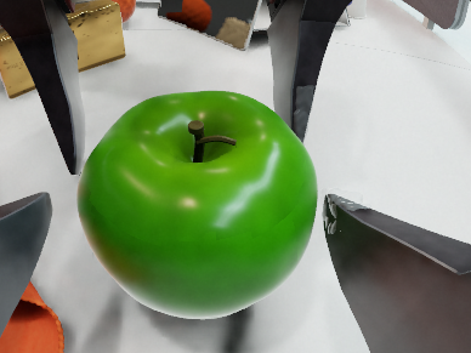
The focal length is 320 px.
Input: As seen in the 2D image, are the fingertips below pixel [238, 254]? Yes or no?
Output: No.
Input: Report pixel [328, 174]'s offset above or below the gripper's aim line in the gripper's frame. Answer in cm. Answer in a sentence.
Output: You'd move 2.5 cm down.
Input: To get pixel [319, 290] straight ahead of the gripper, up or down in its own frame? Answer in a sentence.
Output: Shift down.
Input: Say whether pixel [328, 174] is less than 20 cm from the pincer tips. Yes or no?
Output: yes
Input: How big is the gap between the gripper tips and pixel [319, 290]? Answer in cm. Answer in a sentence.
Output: Distance is 7.7 cm.
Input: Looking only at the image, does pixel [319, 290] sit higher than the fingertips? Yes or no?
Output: No.
